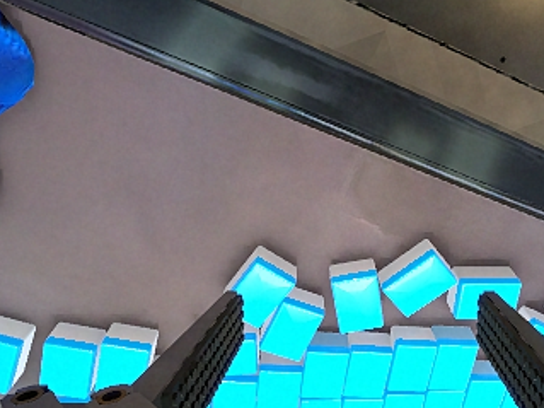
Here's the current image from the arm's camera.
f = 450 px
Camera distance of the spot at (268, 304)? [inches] 14.0 inches
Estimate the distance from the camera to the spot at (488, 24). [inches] 26.0 inches
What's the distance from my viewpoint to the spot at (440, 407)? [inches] 15.5 inches
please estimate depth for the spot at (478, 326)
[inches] 6.6 inches
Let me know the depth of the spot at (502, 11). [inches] 25.6 inches
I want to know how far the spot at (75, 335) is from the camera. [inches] 15.5 inches
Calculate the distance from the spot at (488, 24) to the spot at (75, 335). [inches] 26.8 inches
